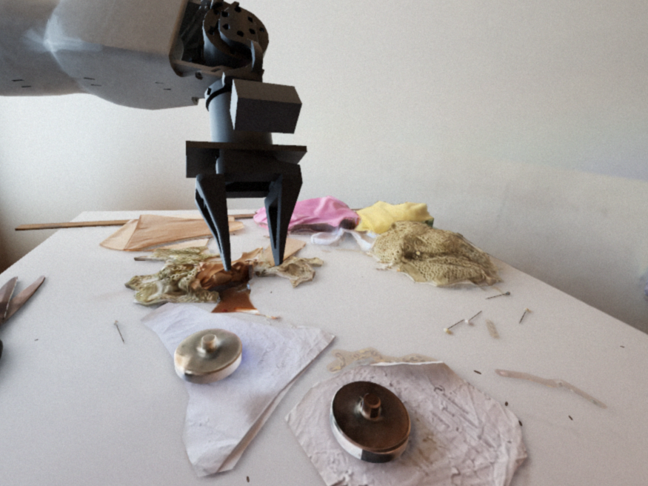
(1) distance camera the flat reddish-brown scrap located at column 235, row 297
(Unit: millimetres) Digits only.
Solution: 460
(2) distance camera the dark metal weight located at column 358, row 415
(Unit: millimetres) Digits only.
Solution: 286
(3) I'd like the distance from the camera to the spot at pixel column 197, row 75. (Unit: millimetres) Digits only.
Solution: 274
